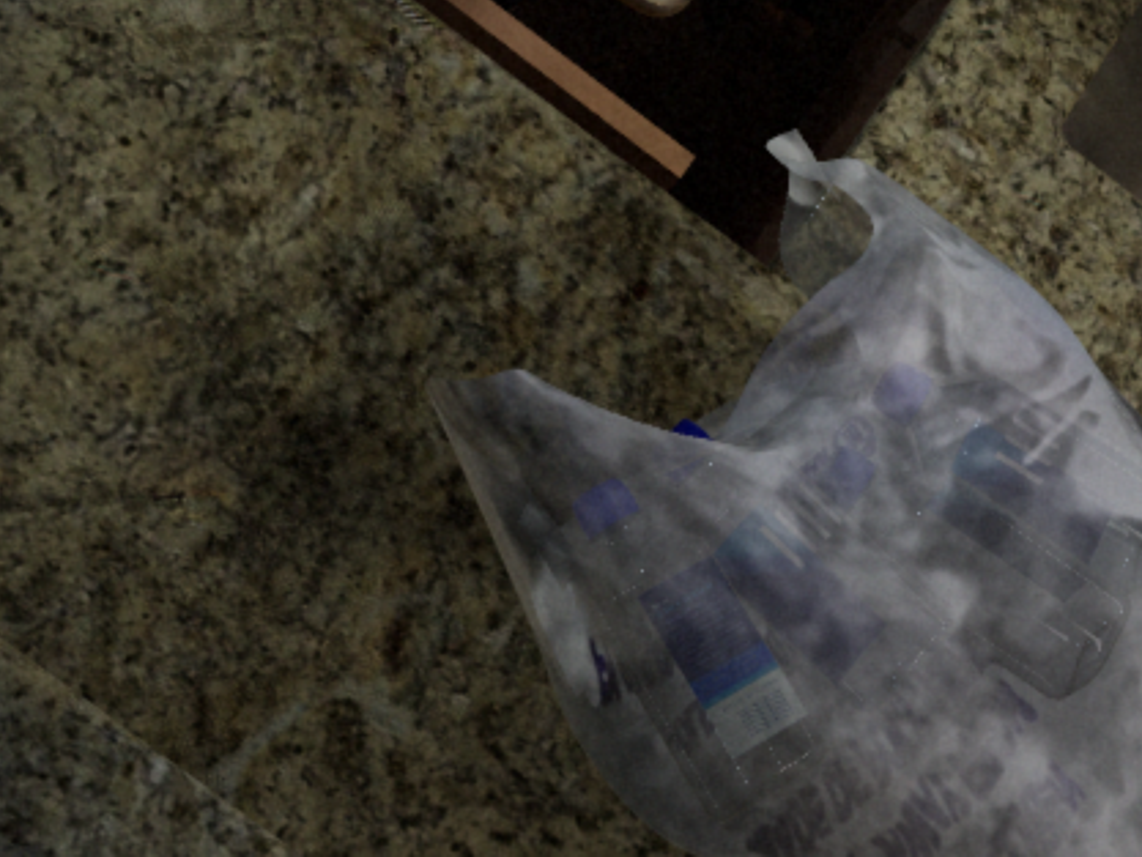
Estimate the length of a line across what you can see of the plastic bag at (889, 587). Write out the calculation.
Actual span ≈ 33.6 cm
Opposite edges: (608, 783), (1140, 413)
Span in pixels = sqrt((1140 - 608)^2 + (783 - 413)^2) = 648 px
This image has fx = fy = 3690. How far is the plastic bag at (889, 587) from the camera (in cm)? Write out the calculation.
Distance from the camera = focal length * actual span / span in pixels = 3690 * 33.6 / 648 = 191.3 cm
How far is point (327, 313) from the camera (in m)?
1.93
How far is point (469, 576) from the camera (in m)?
1.90
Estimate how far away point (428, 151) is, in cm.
199.4
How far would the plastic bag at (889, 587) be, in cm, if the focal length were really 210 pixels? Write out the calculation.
Distance from the camera = focal length * actual span / span in pixels = 210 * 33.6 / 648 = 10.9 cm
